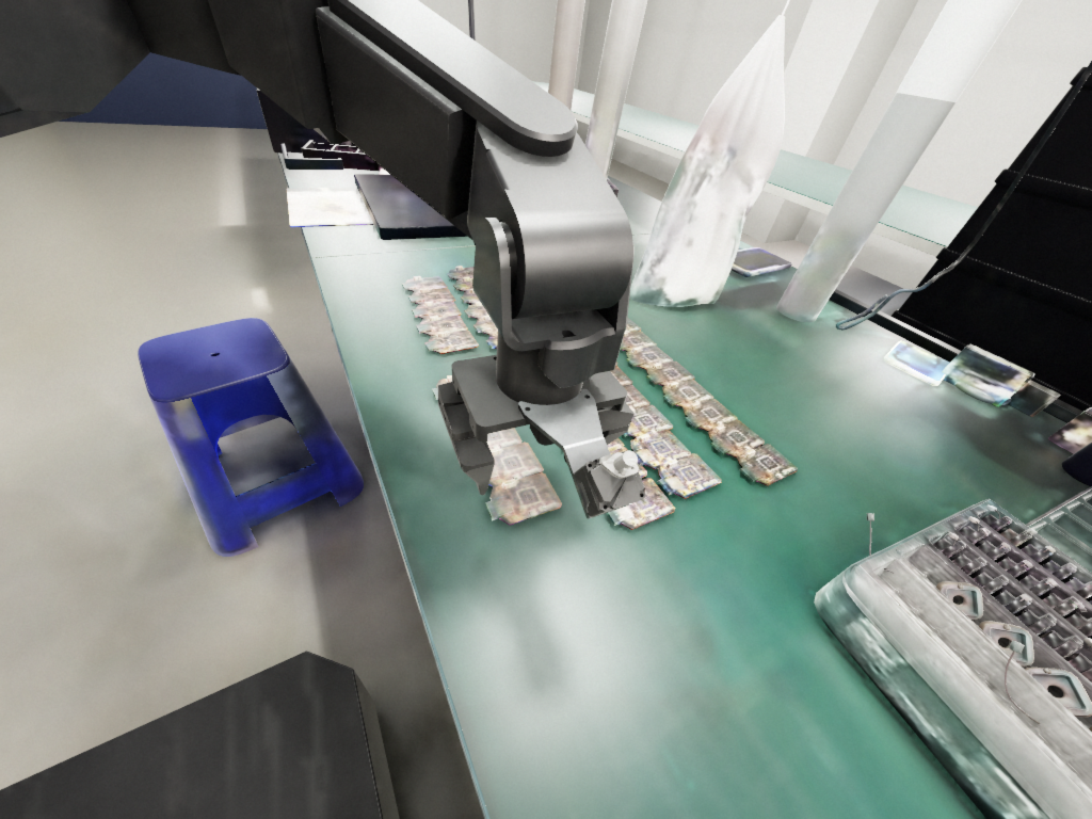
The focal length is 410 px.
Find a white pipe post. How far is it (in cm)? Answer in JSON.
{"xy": [846, 238], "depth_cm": 59.5}
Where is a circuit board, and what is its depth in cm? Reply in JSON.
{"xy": [507, 497], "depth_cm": 35.1}
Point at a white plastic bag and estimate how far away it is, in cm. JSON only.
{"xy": [732, 169], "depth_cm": 53.0}
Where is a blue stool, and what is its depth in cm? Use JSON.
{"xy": [223, 371], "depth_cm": 86.5}
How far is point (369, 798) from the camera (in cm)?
56.3
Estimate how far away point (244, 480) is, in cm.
118.9
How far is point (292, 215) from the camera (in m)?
0.753
